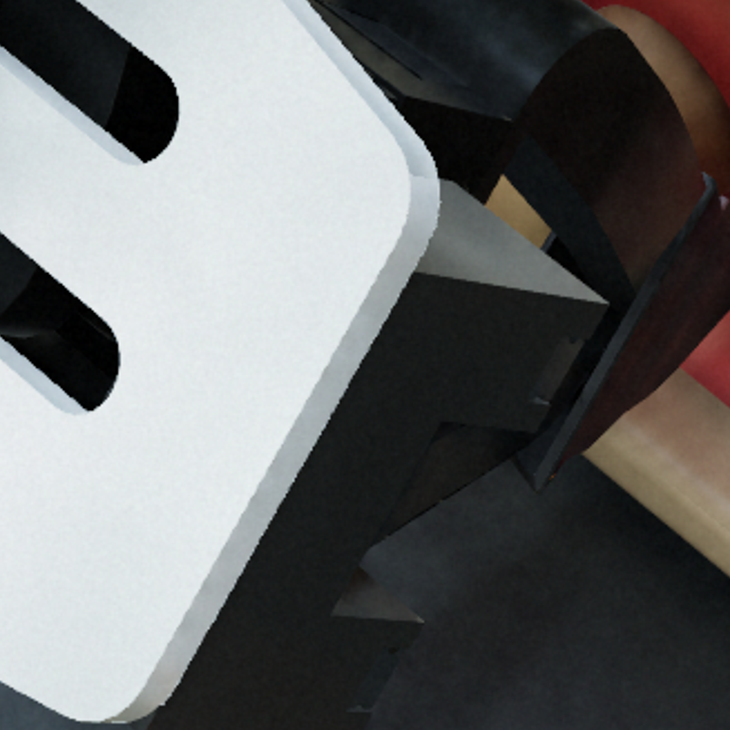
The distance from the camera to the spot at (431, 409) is 34 cm.
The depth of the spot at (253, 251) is 33 cm.
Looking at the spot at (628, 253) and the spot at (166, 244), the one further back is the spot at (628, 253).
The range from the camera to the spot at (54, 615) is 34 cm.
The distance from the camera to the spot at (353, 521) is 34 cm.
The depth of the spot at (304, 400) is 33 cm.
